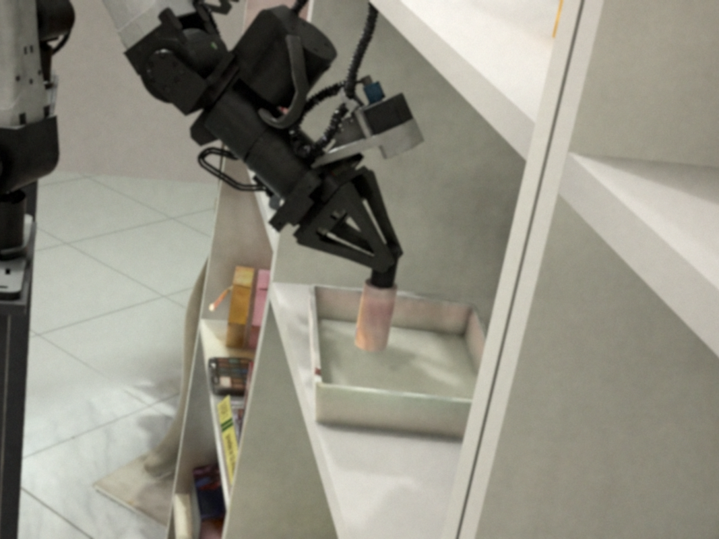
### What's the z-distance of the spot at pixel [434, 389] from the camera (centimetres)?
about 107.4 cm

### What's the z-distance of the spot at pixel [588, 111] from the camera (centimetres)?
about 51.3 cm

### What's the z-distance of the bottle at [374, 310] from the camera (centimetres)?
about 102.4 cm

### What's the z-distance of the spot at pixel [660, 249] from the camera (centimetres)?
about 43.2 cm

### What's the z-distance of the spot at pixel [465, 1] from the camera (centimetres)?
about 85.6 cm

### What's the z-distance of the spot at pixel [649, 50] from the camera (centimetres)?
about 50.7 cm

